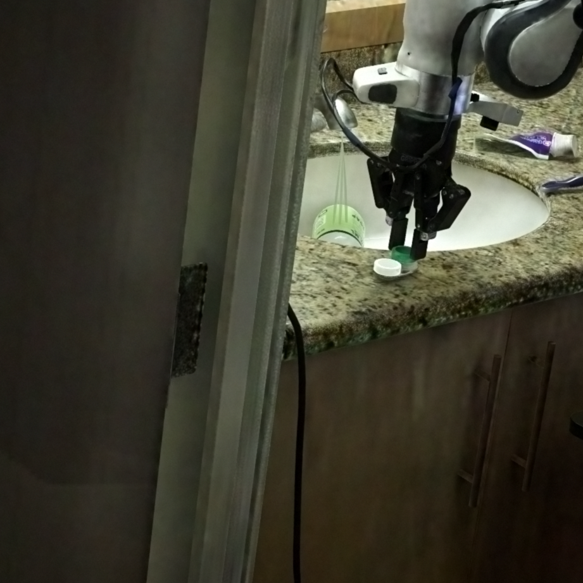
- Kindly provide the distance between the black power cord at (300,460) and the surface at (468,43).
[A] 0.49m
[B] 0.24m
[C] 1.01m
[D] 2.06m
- A
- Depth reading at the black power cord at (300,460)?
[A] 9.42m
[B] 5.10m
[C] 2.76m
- C
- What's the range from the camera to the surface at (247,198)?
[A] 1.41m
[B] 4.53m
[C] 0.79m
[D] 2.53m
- D
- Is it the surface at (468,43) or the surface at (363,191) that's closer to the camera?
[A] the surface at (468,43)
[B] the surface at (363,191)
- A
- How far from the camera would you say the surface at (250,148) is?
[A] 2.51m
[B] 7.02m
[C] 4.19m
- A
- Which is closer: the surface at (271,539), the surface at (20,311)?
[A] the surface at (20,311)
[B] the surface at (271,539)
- A
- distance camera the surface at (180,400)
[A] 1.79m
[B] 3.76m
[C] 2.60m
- C
